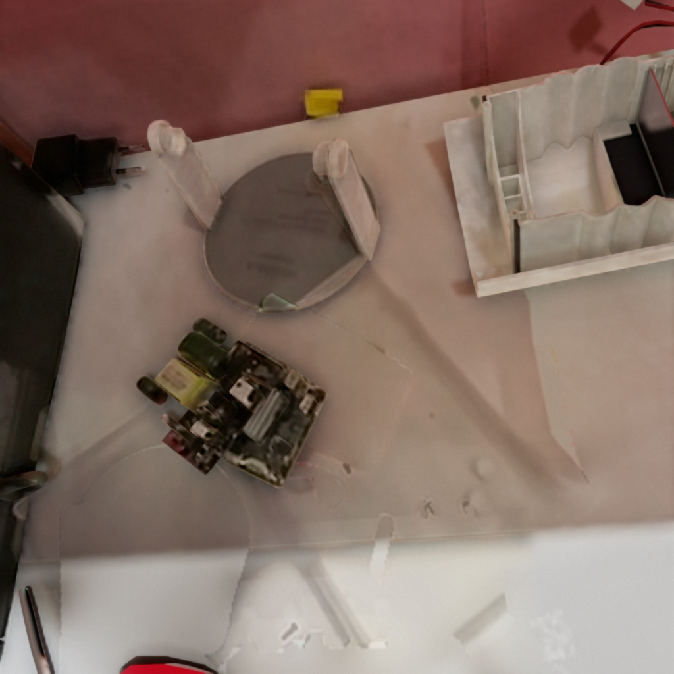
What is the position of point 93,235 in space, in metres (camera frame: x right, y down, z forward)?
(-0.152, -0.063, 0.416)

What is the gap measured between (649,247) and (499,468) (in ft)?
0.372

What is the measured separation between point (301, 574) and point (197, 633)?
2.14 inches

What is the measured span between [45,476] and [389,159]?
0.249 m

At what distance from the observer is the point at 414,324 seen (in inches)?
13.29

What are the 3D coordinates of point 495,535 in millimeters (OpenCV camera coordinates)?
(68, 85, 288)

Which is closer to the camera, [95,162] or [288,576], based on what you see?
[288,576]

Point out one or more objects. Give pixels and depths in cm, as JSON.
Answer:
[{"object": "small yellow block", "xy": [330, 99], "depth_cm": 39.6}, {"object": "black power plug", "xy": [60, 161], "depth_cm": 41.2}, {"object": "white plastic housing", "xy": [591, 162], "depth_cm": 33.6}, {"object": "circuit board", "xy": [247, 430], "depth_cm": 32.6}, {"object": "stand", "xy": [321, 226], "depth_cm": 36.6}]

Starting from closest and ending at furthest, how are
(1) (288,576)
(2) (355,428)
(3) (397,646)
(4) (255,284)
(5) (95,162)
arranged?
1. (3) (397,646)
2. (1) (288,576)
3. (2) (355,428)
4. (4) (255,284)
5. (5) (95,162)

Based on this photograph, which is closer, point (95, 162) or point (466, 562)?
point (466, 562)

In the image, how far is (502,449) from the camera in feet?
0.991

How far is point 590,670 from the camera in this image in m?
0.260

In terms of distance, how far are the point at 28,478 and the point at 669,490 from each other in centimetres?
28.4

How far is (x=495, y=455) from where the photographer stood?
0.990 feet

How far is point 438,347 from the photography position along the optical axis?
329 mm

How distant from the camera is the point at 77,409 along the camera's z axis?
367 millimetres

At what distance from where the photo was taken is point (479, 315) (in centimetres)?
33.1

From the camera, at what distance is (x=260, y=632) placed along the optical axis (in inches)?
11.64
